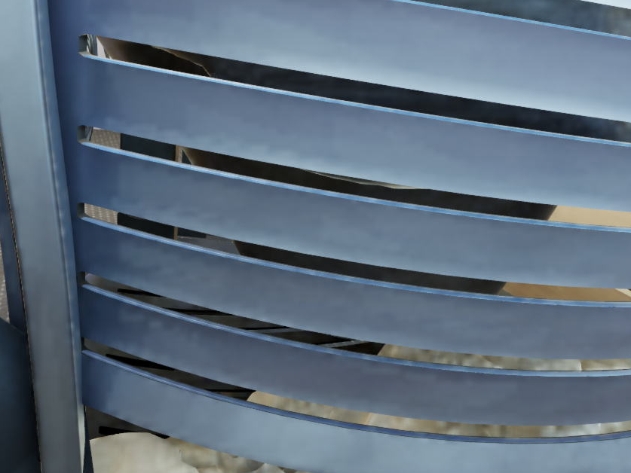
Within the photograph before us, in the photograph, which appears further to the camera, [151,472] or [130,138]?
[130,138]

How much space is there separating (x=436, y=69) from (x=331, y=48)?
27mm

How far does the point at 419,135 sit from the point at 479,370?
8.1 cm

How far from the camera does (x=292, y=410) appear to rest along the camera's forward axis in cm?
34.8

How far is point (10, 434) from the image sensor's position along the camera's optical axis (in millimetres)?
173

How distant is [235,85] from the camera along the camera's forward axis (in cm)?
15.1

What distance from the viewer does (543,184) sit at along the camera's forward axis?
16.2 cm

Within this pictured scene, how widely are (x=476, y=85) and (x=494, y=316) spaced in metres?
0.07

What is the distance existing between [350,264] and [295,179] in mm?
78

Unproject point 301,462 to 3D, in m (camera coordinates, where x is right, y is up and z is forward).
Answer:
(-0.005, -0.074, 0.180)

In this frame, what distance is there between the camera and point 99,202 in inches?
6.91

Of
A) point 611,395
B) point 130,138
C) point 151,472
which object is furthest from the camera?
point 130,138

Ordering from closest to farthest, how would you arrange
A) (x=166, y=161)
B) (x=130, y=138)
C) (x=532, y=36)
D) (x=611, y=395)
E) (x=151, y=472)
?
(x=532, y=36), (x=166, y=161), (x=611, y=395), (x=151, y=472), (x=130, y=138)

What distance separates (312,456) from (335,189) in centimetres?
21.6

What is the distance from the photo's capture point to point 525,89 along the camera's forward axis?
0.15m

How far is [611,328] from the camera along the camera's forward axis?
0.623 feet

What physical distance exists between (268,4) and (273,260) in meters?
0.27

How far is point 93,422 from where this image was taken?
0.33 meters

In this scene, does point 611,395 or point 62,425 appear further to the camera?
point 611,395

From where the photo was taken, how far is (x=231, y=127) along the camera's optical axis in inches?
6.18

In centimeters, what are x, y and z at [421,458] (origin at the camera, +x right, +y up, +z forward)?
(3.5, -7.4, 18.5)

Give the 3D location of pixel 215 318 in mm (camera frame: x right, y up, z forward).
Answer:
(-89, -74, 498)
